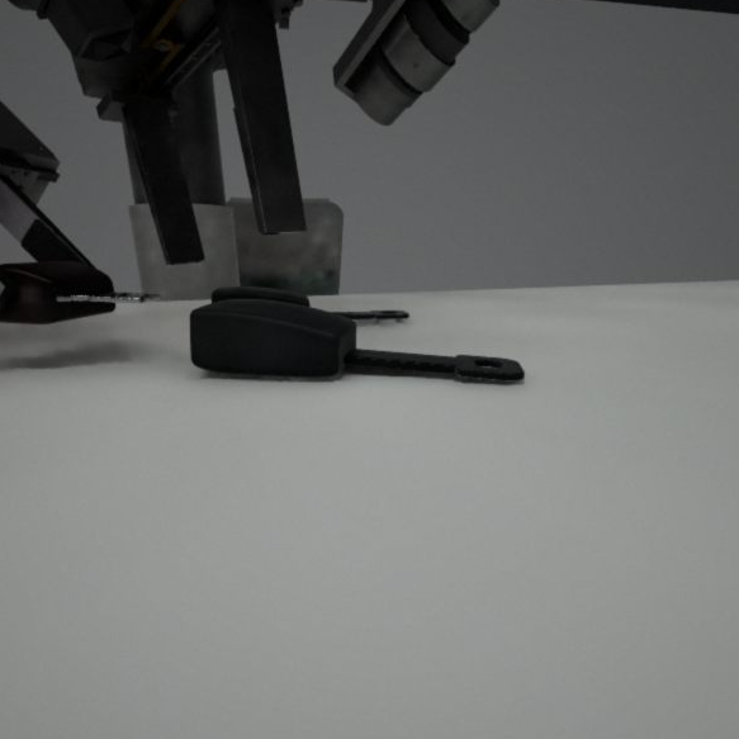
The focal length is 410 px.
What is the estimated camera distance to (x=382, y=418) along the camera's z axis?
0.488 ft

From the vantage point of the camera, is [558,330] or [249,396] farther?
[558,330]

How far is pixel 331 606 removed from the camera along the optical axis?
0.231 feet

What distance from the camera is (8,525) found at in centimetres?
9.2

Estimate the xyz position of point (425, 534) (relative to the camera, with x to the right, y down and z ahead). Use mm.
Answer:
(12, 35, 88)

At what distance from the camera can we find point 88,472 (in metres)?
0.114

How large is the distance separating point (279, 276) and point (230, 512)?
60.17 inches

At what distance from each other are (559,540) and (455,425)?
0.196ft

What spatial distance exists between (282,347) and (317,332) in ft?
0.060

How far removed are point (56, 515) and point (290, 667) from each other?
0.236 feet

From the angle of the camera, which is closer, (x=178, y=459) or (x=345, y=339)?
(x=178, y=459)

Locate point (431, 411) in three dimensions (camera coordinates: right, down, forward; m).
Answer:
(0.023, 0.016, 0.155)

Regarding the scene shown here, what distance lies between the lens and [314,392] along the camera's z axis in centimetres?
17.8

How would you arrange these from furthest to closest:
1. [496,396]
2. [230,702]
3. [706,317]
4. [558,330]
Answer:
[706,317] > [558,330] > [496,396] > [230,702]

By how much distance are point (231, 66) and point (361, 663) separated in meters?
0.202

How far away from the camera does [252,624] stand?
6.7 centimetres

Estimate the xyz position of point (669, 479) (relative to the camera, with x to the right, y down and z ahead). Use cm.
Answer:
(7.7, 2.9, 10.8)

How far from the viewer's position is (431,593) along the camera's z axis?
0.073 meters

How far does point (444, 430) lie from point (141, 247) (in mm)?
654

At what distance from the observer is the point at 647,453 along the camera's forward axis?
122 millimetres

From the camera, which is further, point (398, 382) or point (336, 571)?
point (398, 382)

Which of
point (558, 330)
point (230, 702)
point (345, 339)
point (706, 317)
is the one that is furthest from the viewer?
point (706, 317)

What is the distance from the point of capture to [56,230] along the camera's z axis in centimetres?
25.6
